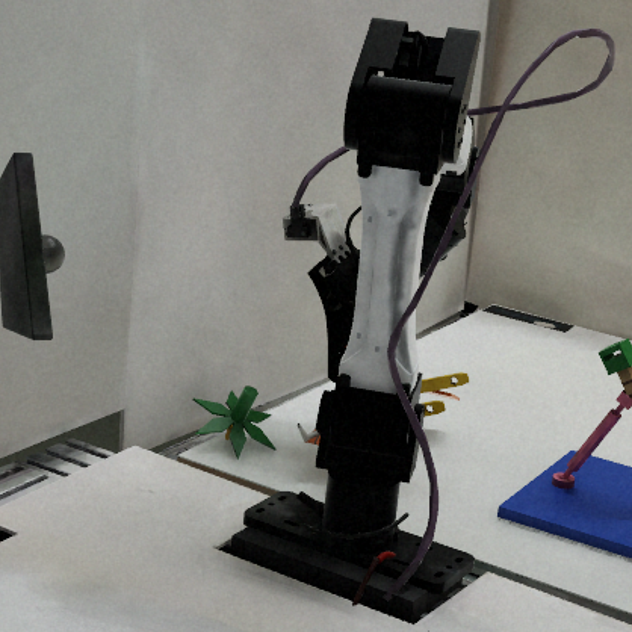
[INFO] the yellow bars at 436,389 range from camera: 6 ft
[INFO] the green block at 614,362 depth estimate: 5 ft
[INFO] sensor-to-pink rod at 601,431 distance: 5 ft
